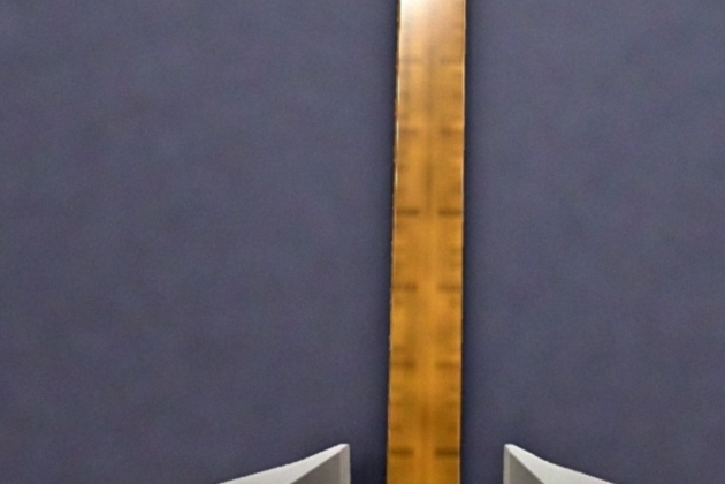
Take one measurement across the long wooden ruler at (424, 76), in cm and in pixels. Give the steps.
Physical size ≈ 2.3 cm
Opposite edges: (395, 76), (464, 77)
Apparent size = √((464 − 395)² + (77 − 76)²) = 69 px
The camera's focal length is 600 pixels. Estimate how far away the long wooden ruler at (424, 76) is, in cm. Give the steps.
Depth = focal length × physical size ÷ apparent size = 600 × 2.3 ÷ 69 = 20.0 cm
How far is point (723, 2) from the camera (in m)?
0.210
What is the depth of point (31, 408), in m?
0.196
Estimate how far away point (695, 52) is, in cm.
20.8
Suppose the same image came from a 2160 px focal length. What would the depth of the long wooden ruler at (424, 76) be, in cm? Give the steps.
Depth = focal length × physical size ÷ apparent size = 2160 × 2.3 ÷ 69 = 72.0 cm
